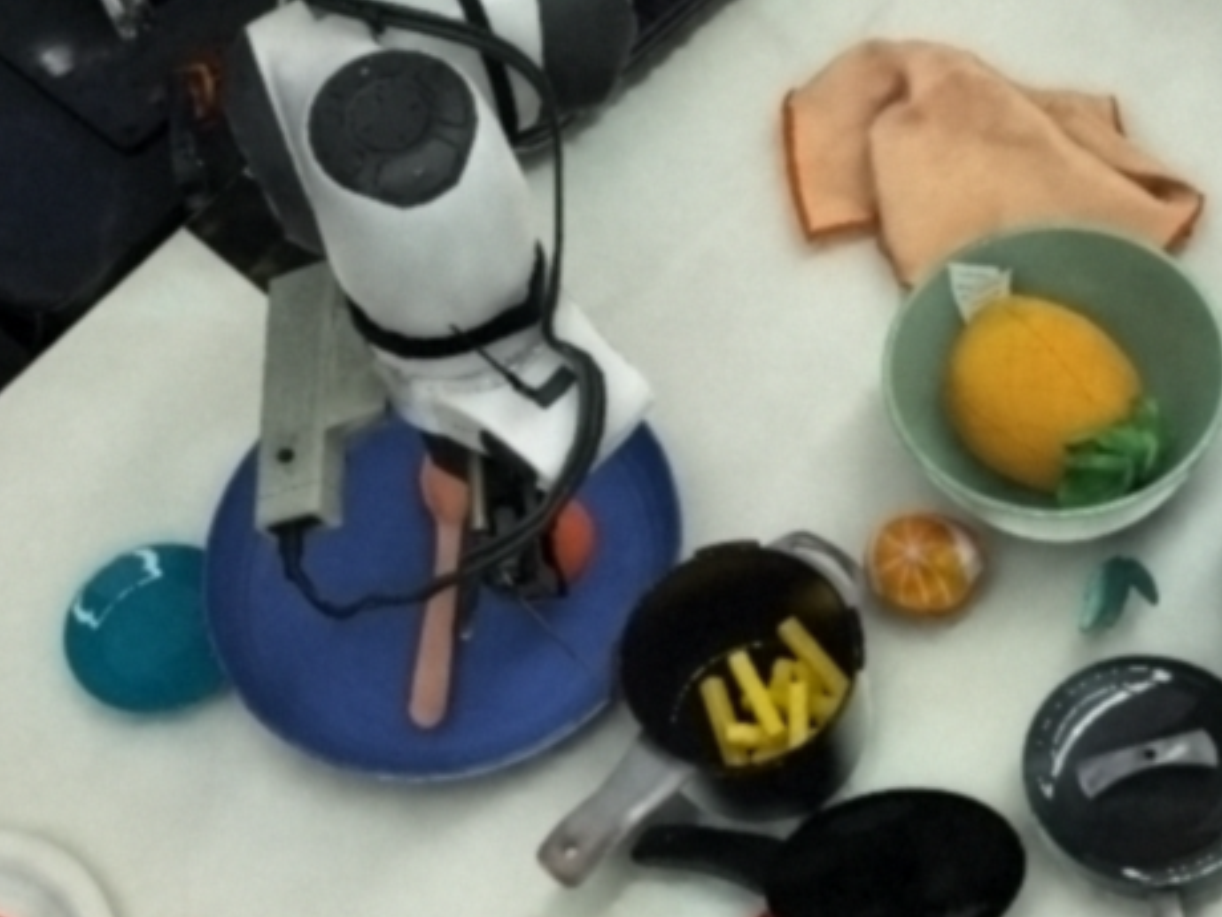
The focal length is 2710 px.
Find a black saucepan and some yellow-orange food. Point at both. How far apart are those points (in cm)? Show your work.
Black saucepan: at (742, 588), depth ≈ 132.5 cm
Yellow-orange food: at (1050, 378), depth ≈ 132.3 cm
Offset across the image ≈ 18.2 cm
Depth offset = 132.5 - 132.3 = 0.2 cm
Total distance = sqrt(offset across the image^2 + depth offset^2) = sqrt(18.2^2 + 0.2^2) = 18.2 cm
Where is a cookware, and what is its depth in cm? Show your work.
Position in the image: (1111, 758)
Opposite edges: (1148, 654), (1148, 882)
Span in the image = 882 - 654 = 228 px
Physical span ≈ 11.0 cm
Distance from the camera = focal length * physical span / span in the image = 2710 * 11.0 / 228 = 130.7 cm
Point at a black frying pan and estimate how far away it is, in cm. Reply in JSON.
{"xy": [907, 897], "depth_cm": 122.8}
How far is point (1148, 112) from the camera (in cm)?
150.8
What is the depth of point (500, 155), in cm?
109.1
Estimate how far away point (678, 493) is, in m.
1.416
